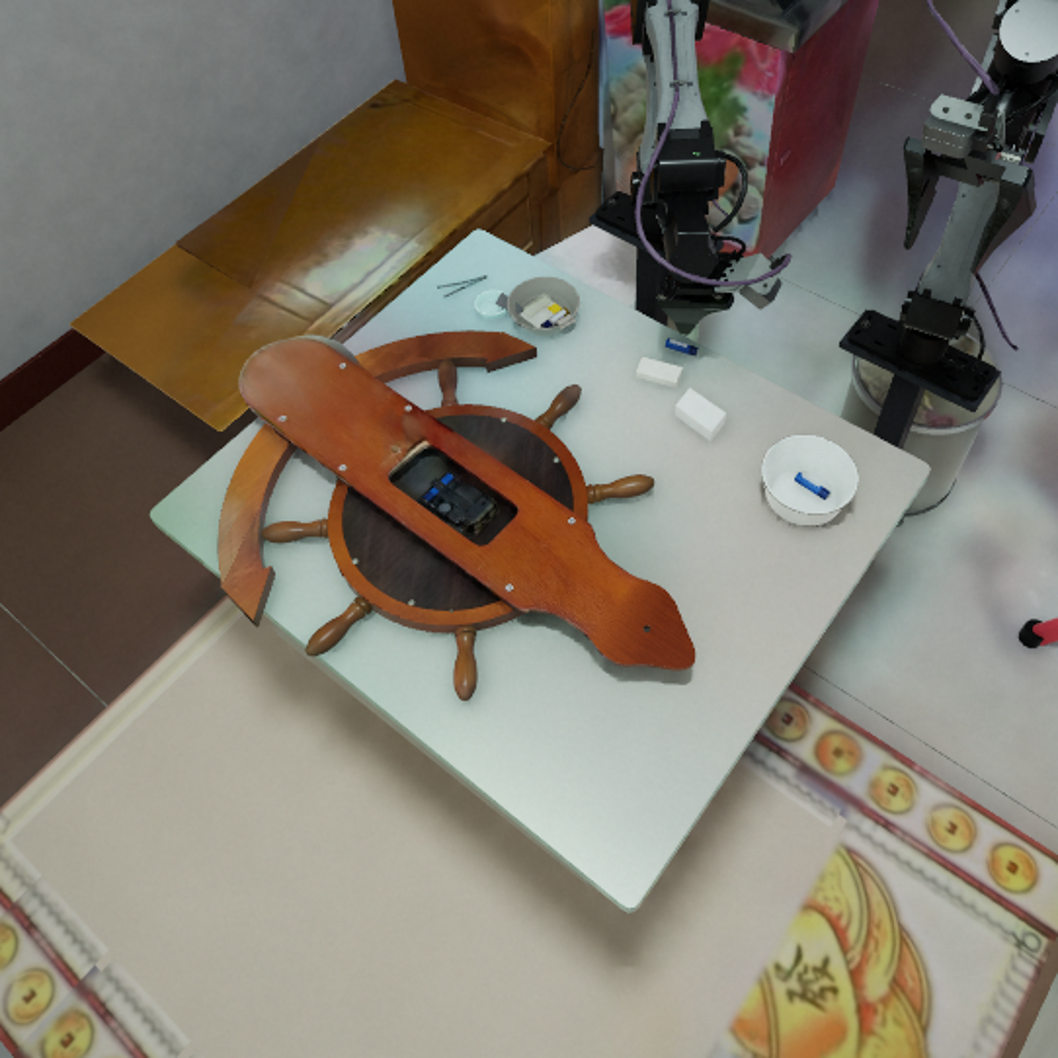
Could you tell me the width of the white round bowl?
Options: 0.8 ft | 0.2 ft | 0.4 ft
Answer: 0.4 ft
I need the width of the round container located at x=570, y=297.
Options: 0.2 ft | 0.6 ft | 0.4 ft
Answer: 0.4 ft
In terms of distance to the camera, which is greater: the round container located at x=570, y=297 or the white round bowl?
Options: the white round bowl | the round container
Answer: the round container
